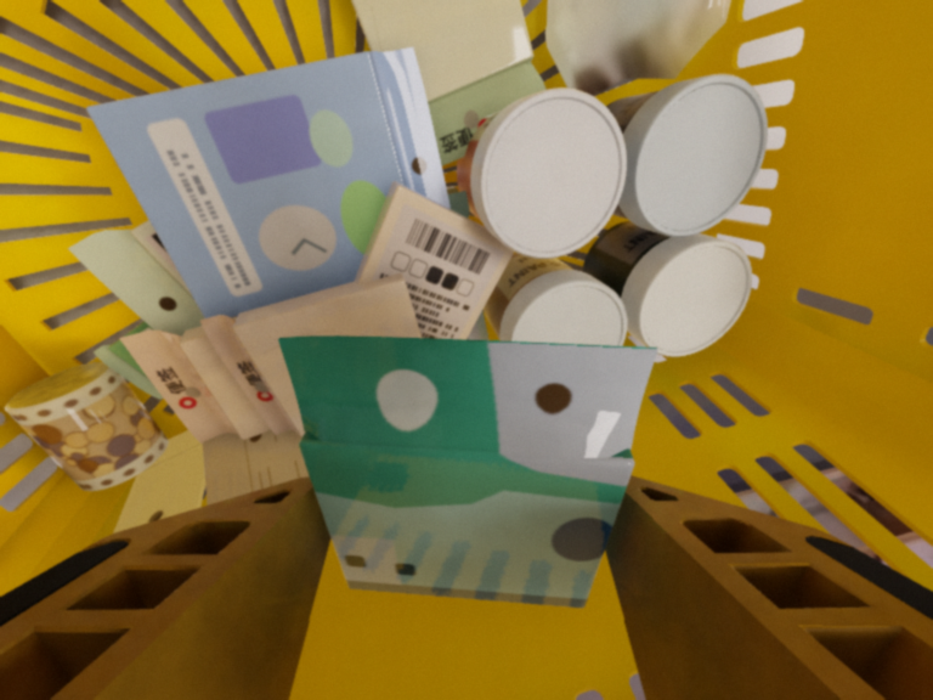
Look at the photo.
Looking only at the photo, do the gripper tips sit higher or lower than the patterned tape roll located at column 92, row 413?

Lower.

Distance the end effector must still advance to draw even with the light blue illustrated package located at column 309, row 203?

Approx. 3.5 inches.

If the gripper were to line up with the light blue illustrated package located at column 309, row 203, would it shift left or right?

Left.

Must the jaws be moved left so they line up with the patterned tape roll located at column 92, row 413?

Yes.

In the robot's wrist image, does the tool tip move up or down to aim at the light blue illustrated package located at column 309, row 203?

Up.

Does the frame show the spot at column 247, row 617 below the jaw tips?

Yes.

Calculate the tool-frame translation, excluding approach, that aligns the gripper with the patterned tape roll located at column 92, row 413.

Left 6.4 inches, down 1.1 inches.

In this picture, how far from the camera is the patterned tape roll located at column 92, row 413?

Approx. 6.6 inches.

